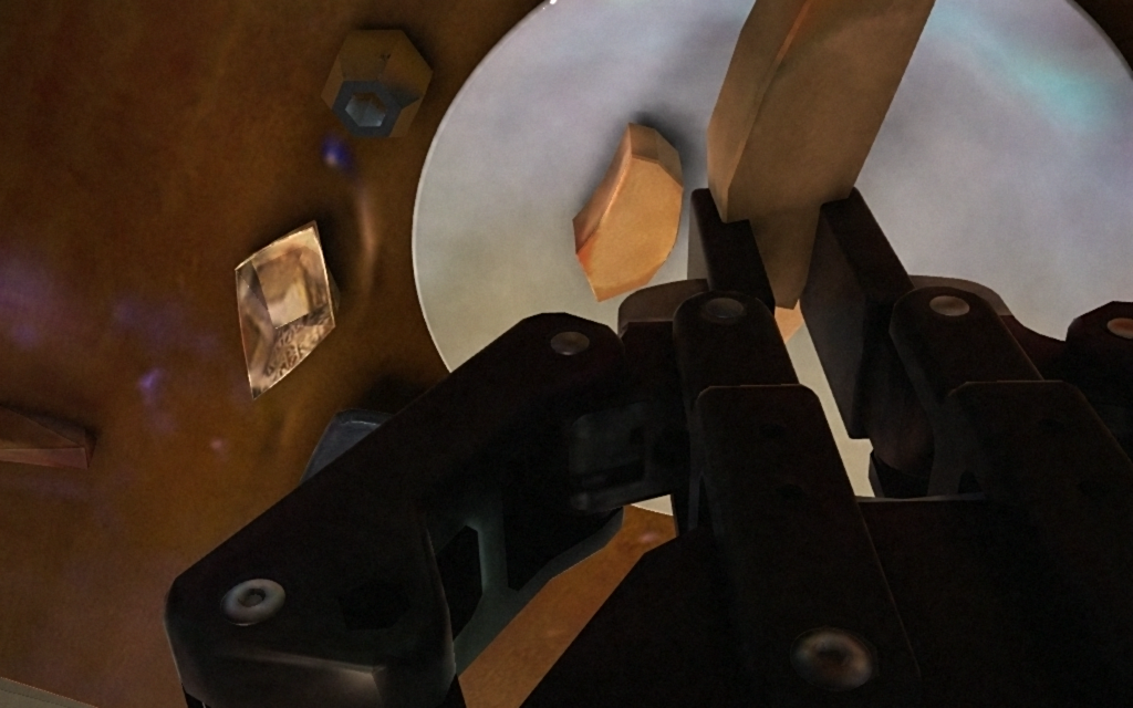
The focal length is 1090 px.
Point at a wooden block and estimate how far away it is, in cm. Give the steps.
Pixel: (616, 256)
Opposite edges: (591, 287), (673, 147)
Apparent size = sqrt((673 - 591)^2 + (287 - 147)^2) = 162 px
True size: about 5.0 cm
Depth = focal length * true size / apparent size = 1090 * 5.0 / 162 = 33.6 cm
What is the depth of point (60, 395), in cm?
42.0
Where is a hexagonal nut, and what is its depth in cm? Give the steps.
Pixel: (381, 74)
Opposite edges: (353, 137), (401, 30)
Apparent size = sqrt((401 - 353)^2 + (137 - 30)^2) = 117 px
True size: about 3.3 cm
Depth = focal length * true size / apparent size = 1090 * 3.3 / 117 = 30.7 cm
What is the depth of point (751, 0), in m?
0.289
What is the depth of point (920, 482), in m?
0.134
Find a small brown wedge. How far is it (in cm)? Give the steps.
Pixel: (61, 450)
Opposite edges: (38, 464), (49, 417)
Apparent size = sqrt((49 - 38)^2 + (464 - 417)^2) = 48 px
True size: about 1.9 cm
Depth = focal length * true size / apparent size = 1090 * 1.9 / 48 = 43.1 cm
